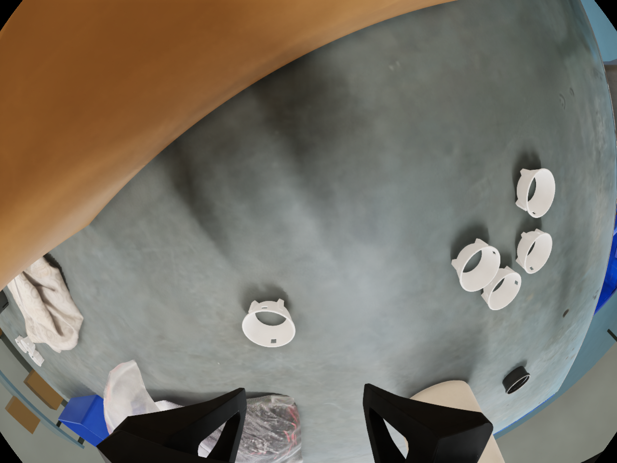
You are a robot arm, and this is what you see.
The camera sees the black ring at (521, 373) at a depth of 23.8 centimeters.
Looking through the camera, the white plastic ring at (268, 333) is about 18.7 centimeters away.
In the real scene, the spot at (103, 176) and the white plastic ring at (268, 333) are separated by 16.0 centimeters, point to point.
